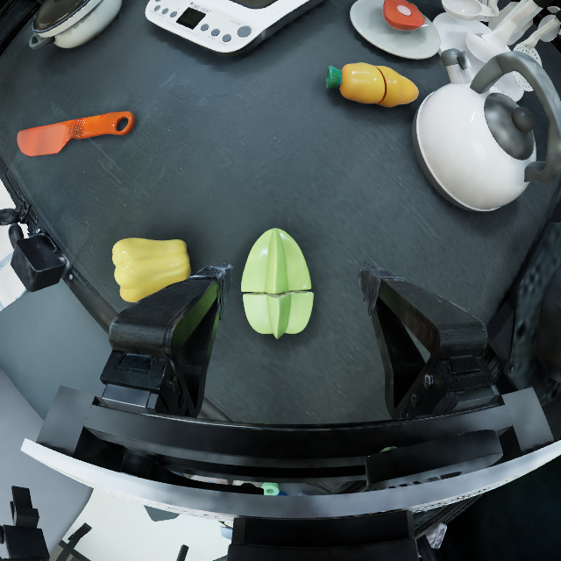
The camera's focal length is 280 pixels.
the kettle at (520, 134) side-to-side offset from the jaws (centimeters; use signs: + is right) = +16.7
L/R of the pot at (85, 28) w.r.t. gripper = left
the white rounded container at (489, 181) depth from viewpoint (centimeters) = 16.6
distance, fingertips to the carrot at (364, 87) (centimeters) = 15.9
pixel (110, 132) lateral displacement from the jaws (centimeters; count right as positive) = -17.4
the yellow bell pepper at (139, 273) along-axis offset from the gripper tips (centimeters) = 1.8
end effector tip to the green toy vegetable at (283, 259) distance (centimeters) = 4.5
